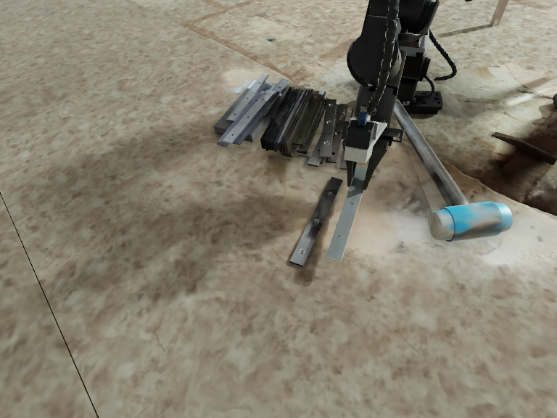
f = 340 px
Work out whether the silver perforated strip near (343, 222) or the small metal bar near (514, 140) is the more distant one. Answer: small metal bar
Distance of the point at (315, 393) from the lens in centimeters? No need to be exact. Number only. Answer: 39
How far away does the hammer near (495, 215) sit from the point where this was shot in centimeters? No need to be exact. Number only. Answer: 47
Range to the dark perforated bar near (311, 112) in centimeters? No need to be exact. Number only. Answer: 71
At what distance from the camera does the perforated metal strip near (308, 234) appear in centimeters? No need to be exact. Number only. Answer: 53
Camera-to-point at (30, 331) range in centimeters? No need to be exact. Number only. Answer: 47
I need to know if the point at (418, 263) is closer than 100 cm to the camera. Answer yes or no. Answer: yes
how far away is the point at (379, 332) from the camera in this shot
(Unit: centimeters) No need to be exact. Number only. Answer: 43
